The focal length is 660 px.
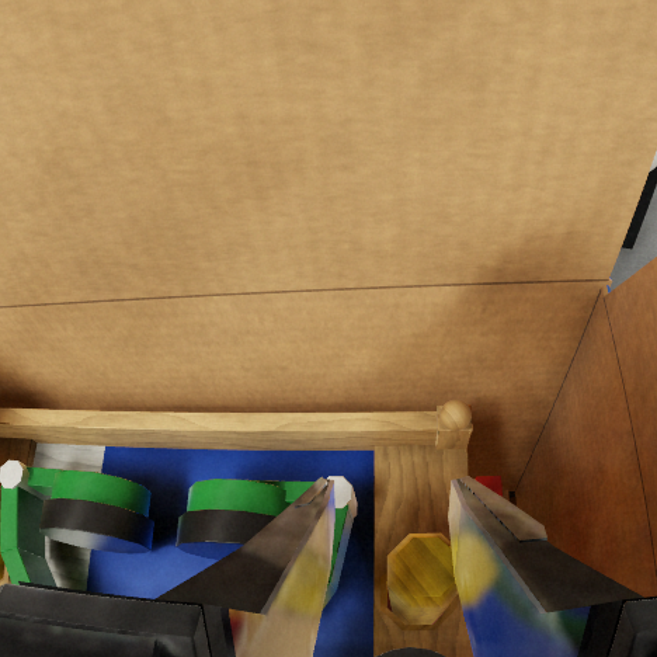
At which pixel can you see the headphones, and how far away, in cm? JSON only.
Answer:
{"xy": [103, 522], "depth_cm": 16.9}

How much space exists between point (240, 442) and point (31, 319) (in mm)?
75

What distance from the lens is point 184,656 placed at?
0.057 m

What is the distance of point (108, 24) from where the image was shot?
102mm

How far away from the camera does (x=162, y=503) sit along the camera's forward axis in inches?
7.98

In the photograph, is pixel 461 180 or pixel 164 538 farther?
pixel 164 538

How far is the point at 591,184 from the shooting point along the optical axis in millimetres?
131

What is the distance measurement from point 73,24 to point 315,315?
98 millimetres

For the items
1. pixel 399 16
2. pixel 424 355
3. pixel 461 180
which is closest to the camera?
pixel 399 16

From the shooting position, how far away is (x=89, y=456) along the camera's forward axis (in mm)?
213

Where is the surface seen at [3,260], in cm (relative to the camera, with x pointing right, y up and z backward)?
(-8.5, 1.8, -15.6)

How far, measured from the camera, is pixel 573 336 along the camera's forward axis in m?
0.182

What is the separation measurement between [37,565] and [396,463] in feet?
0.381

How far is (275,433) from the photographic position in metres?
0.194

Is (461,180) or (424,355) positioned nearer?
(461,180)

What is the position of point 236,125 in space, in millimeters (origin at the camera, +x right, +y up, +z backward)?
(-18, 39, -122)

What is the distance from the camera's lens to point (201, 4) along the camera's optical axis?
0.326 ft
